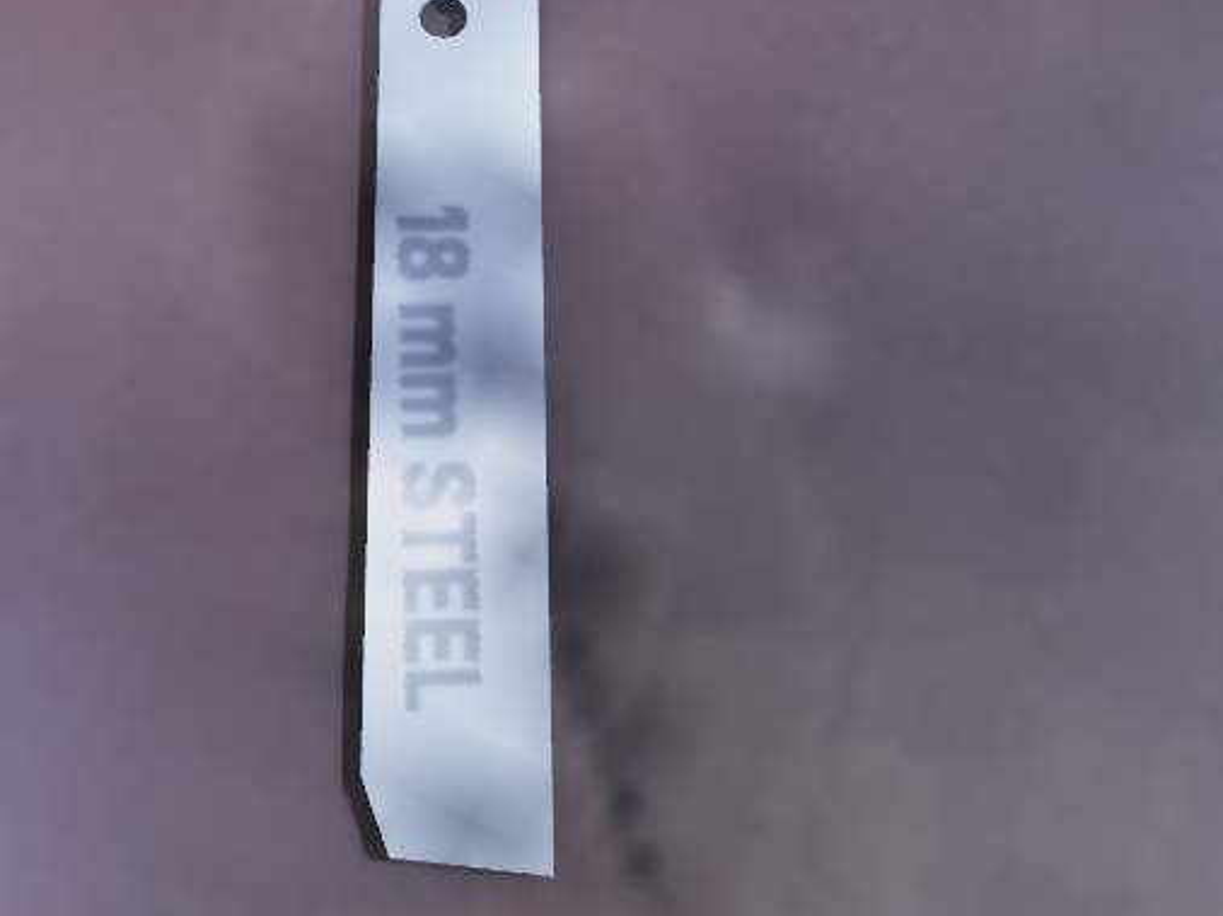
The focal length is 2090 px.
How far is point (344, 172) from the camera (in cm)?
20.8
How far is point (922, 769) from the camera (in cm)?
19.9
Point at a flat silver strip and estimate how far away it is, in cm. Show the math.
Pixel: (458, 448)
Edges: (370, 399), (543, 399)
Size in pixels = 543 - 370 = 173 px
True size: about 1.6 cm
Distance from the camera = focal length * true size / size in pixels = 2090 * 1.6 / 173 = 19.3 cm
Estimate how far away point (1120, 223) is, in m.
0.219
